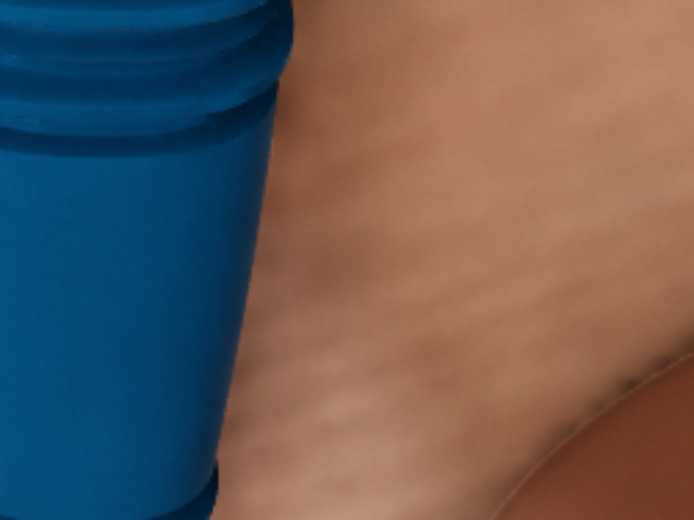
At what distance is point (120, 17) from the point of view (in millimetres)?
113

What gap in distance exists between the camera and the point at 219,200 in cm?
12.5

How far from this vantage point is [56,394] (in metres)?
0.133

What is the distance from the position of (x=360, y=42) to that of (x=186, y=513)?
0.035 metres

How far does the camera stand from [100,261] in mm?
125

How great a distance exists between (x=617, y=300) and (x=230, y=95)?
0.159ft

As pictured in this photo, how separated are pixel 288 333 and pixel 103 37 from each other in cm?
4.5

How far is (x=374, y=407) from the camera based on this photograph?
0.534ft

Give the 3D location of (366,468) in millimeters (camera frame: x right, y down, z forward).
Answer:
(1, 16, 167)

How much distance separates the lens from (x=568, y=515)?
0.516 ft

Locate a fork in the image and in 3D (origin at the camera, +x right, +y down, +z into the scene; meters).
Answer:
(51,53), at (-0.016, -0.011, 0.115)

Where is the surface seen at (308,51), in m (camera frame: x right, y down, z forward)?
(-0.003, -0.014, 0.140)

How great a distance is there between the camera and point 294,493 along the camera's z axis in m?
0.168

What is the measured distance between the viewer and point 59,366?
13.2cm

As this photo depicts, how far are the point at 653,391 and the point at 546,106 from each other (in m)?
0.025
